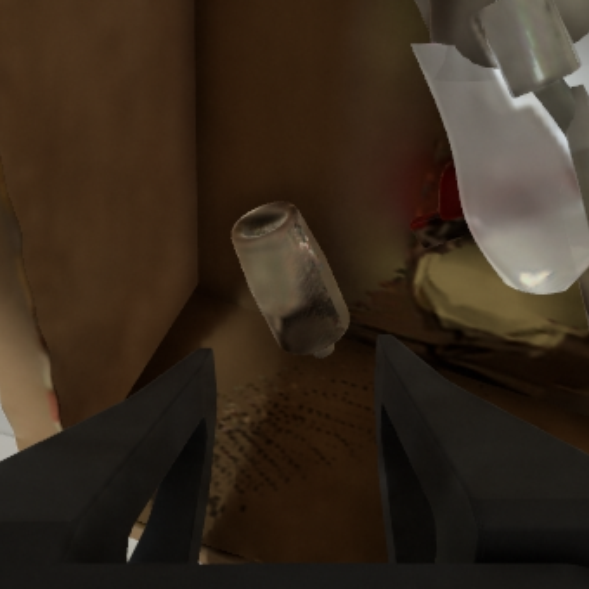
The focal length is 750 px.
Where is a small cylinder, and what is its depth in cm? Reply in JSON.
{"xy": [281, 248], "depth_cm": 15.8}
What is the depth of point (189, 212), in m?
0.174
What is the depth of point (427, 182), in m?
0.155
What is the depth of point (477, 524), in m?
0.069
